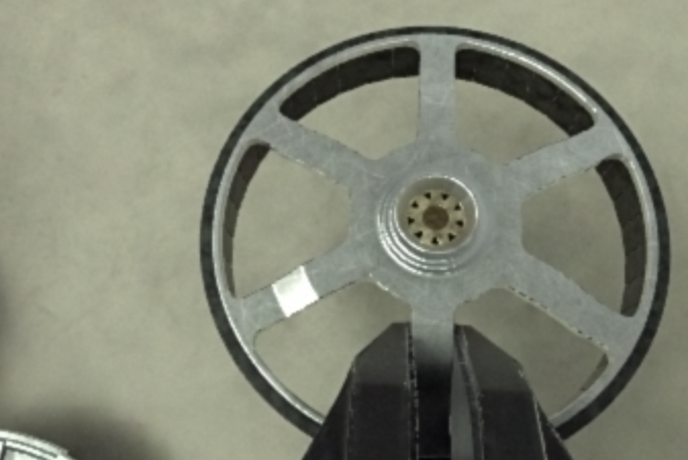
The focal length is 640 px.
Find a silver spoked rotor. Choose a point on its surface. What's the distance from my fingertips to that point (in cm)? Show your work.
Where the fingertips would meet: pixel (431, 336), depth ~ 11.4 cm
Silver spoked rotor: pixel (435, 248), depth ~ 11.0 cm
Forward = object depth - fingertip depth = 11.0 - 11.4 = -0.4 cm
Right of the fingertips ~ 0.0 cm
Down from the fingertips ~ -1.5 cm
Straight-line distance = sqrt(forward**2 + right**2 + down**2) = sqrt((-0.4)**2 + 0.0**2 + (-1.5)**2) = 1.6 cm
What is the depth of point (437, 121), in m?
0.120
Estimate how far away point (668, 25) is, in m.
0.204
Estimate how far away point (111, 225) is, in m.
0.191
